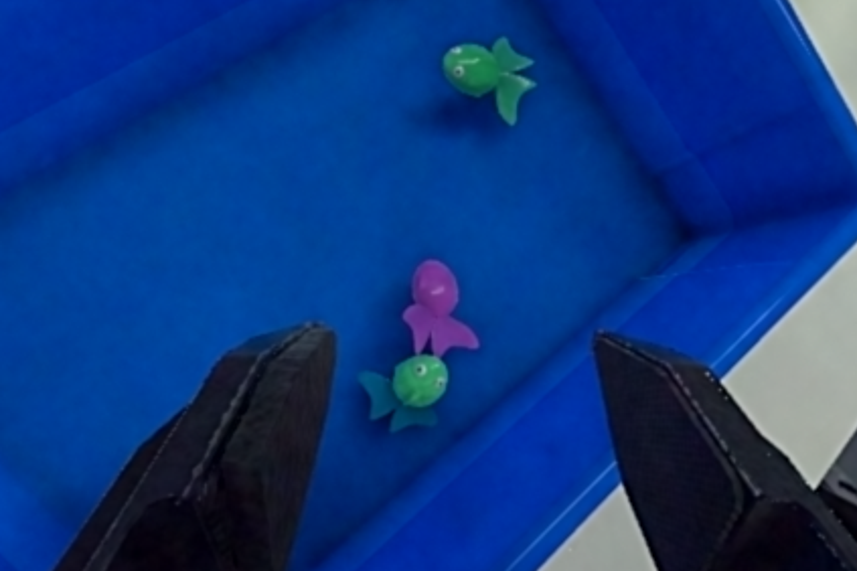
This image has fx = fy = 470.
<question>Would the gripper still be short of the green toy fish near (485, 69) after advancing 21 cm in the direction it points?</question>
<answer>no</answer>
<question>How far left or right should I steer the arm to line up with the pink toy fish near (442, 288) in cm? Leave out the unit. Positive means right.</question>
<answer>-0.6</answer>
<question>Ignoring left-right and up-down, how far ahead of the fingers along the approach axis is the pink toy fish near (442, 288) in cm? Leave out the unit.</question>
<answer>5.5</answer>
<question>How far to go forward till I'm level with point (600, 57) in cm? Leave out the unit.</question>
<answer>14.2</answer>
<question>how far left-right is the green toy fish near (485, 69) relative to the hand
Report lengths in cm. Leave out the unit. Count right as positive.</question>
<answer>+1.1</answer>
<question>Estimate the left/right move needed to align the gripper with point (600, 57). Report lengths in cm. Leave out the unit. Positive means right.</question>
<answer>+6.4</answer>
